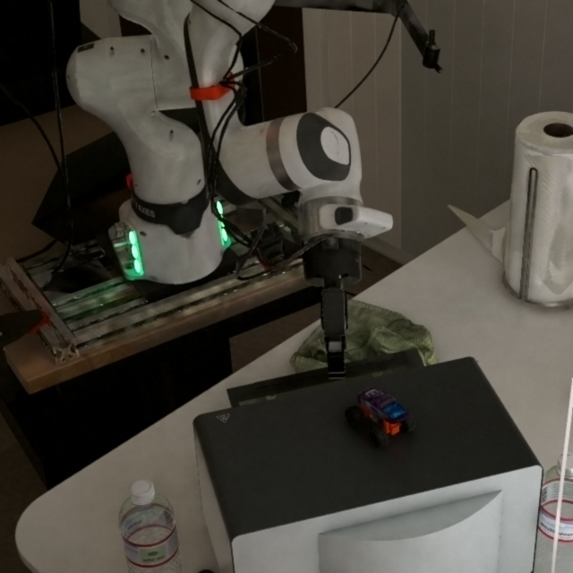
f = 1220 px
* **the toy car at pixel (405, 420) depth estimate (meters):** 1.38
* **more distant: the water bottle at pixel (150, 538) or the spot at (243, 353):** spot at (243, 353)
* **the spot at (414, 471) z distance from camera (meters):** 1.34
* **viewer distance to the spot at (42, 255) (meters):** 2.11
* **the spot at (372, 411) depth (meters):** 1.38
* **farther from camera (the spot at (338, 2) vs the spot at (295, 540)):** spot at (338, 2)
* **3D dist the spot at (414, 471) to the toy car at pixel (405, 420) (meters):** 0.06
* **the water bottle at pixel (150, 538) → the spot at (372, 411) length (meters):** 0.29
